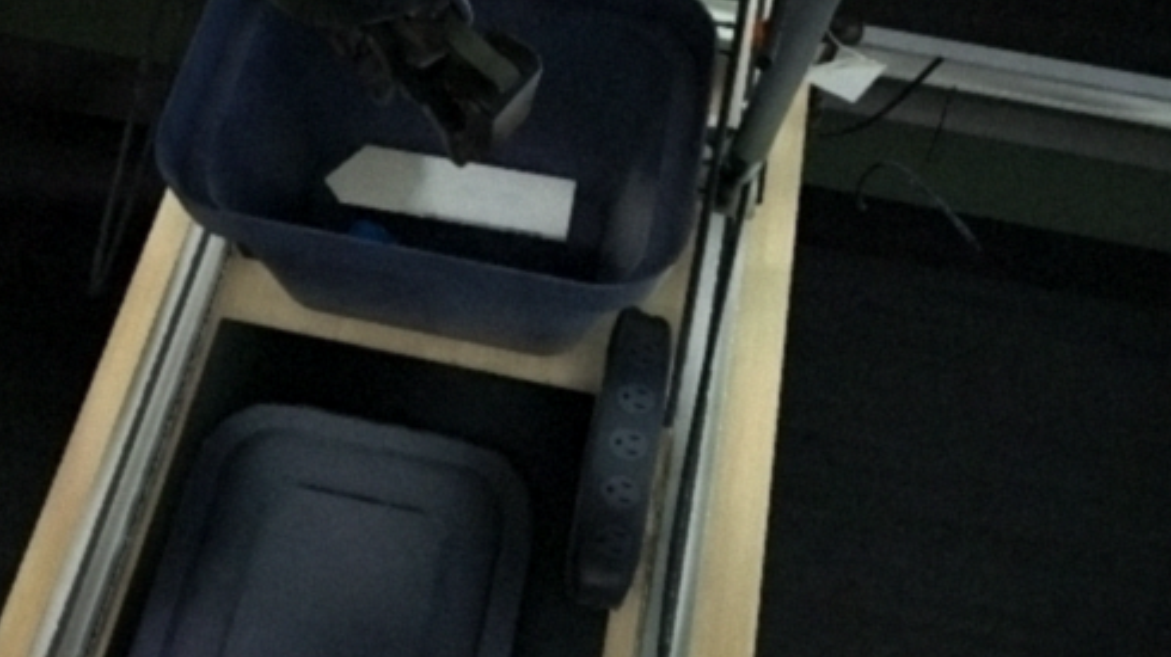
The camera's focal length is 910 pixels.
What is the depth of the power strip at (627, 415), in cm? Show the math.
Actual span ~ 25.1 cm
Endpoints: (595, 608), (645, 310)
Span in the image = sqrt((645 - 595)**2 + (608 - 310)**2) = 302 px
Distance = focal length * actual span / span in the image = 910 * 25.1 / 302 = 75.6 cm
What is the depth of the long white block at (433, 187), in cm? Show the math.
Actual span ~ 22.9 cm
Endpoints: (334, 170), (570, 211)
Span in the image = sqrt((570 - 334)**2 + (211 - 170)**2) = 240 px
Distance = focal length * actual span / span in the image = 910 * 22.9 / 240 = 86.8 cm
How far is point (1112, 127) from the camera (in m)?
1.14
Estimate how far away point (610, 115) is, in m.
0.80
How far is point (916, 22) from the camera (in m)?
1.91
